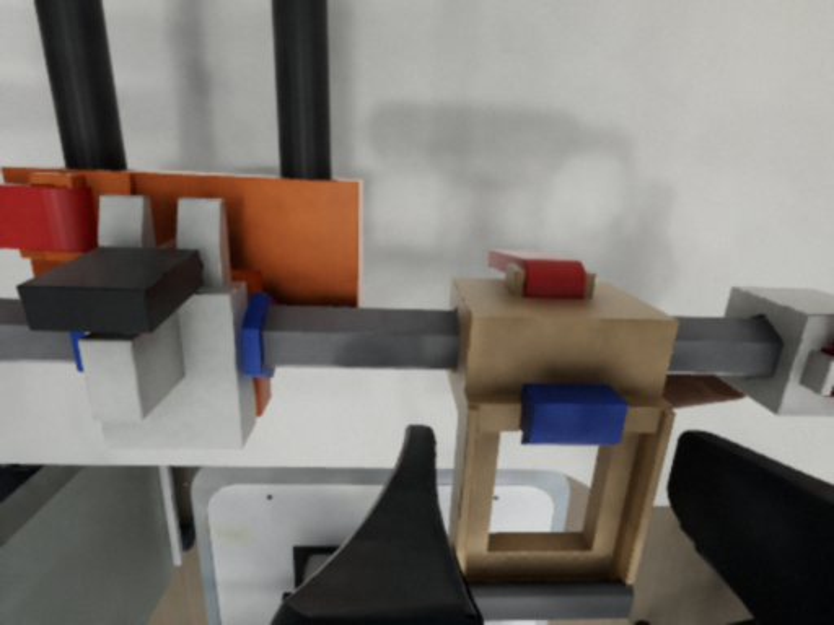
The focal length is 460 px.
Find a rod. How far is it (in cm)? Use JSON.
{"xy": [295, 51], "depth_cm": 11.9}
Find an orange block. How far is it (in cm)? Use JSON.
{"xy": [134, 287], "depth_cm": 8.3}
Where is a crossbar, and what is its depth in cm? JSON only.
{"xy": [383, 332], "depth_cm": 12.0}
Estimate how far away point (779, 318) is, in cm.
12.8
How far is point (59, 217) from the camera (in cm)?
11.5
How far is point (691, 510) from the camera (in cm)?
11.3
